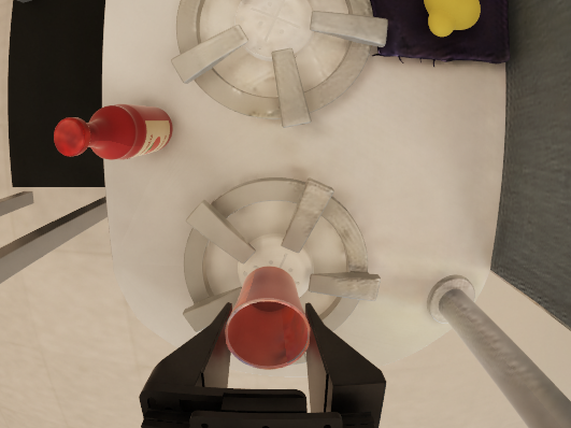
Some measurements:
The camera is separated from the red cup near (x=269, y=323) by 0.221 meters.
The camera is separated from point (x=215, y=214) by 0.235 meters.
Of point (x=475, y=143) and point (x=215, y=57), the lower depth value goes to point (x=215, y=57).
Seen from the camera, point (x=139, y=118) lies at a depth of 0.185 meters.
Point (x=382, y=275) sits 0.272 meters from the camera.
